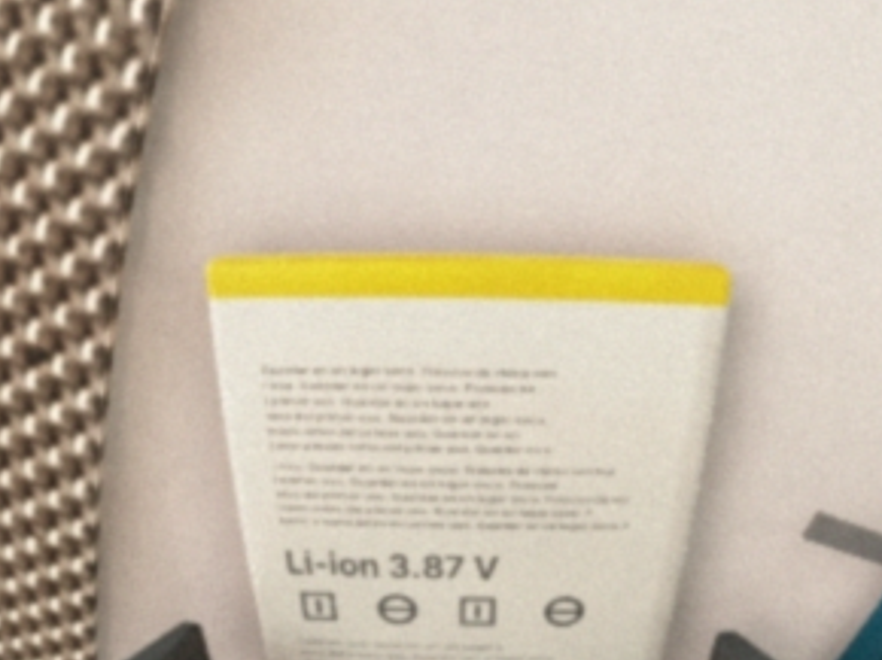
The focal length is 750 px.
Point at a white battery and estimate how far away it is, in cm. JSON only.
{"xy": [503, 418], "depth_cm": 9.5}
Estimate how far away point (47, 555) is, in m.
0.109
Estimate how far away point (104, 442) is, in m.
0.103
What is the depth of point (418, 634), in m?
0.112
